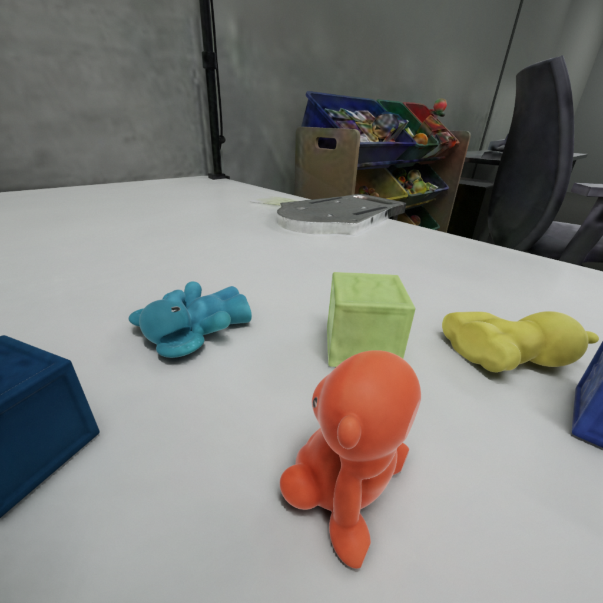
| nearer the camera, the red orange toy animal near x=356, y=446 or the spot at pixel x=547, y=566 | the red orange toy animal near x=356, y=446 |
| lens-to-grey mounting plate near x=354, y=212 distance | 59.4 cm |
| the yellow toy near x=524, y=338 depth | 23.4 cm |
